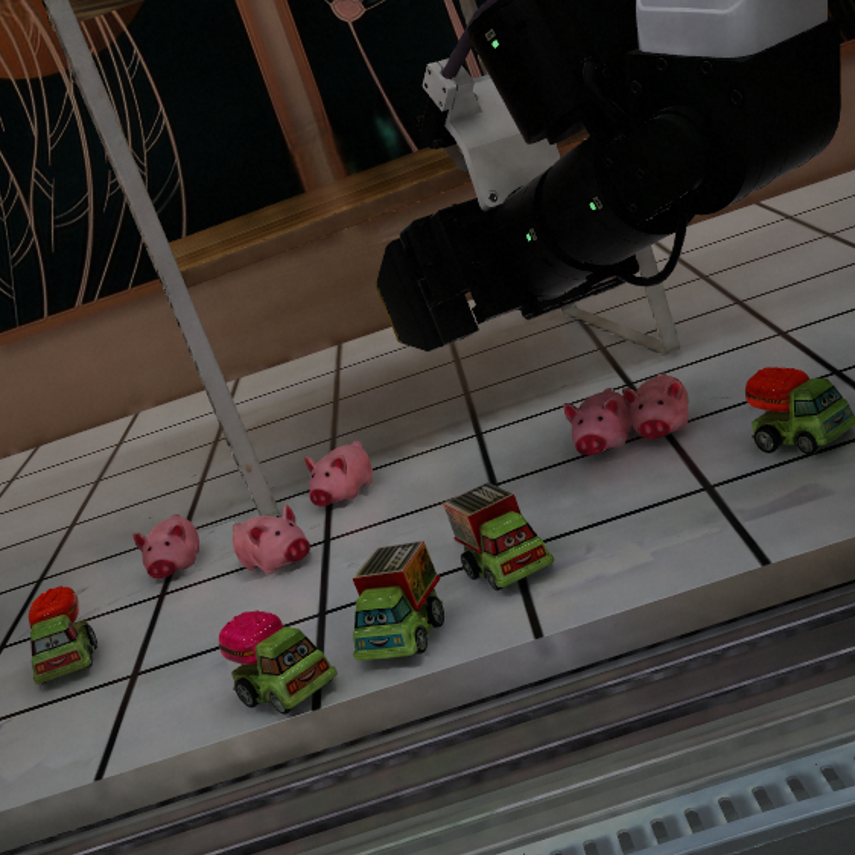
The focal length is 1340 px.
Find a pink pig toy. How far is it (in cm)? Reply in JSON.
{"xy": [253, 549], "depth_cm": 73.7}
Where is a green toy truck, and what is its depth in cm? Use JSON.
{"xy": [396, 584], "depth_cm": 58.9}
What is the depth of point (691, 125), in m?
0.518
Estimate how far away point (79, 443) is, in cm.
120.7
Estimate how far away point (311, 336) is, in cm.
124.2
